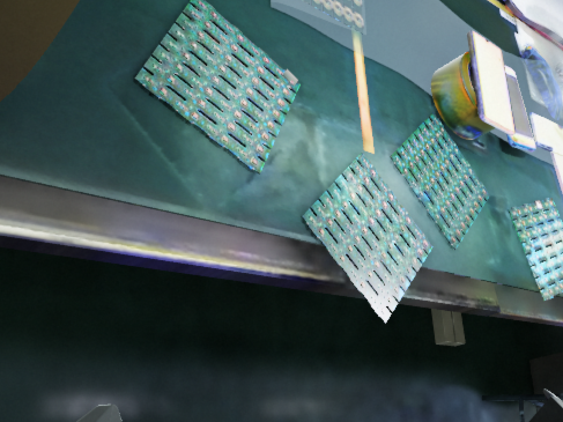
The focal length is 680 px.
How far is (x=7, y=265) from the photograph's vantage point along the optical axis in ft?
4.208

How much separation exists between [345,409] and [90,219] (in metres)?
1.165

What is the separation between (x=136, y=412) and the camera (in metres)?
1.330

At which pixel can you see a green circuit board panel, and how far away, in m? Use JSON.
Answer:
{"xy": [391, 229], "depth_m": 0.727}

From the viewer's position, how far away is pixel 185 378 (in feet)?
4.619

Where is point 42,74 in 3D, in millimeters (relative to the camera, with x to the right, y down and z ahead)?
(-178, -105, 546)

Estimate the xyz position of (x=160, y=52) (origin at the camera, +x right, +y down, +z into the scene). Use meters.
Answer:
(-0.104, -0.141, 0.617)

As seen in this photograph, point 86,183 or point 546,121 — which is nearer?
point 86,183

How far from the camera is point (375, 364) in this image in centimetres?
172.3

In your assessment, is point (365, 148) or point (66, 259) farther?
point (66, 259)

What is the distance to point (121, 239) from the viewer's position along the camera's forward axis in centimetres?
60.4

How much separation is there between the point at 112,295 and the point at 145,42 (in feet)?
2.767

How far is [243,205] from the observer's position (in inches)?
24.44

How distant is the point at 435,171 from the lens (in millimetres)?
815

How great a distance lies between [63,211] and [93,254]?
4.4cm

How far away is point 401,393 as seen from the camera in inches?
68.69

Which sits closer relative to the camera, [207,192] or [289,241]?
[207,192]

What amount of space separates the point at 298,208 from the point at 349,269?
0.079m
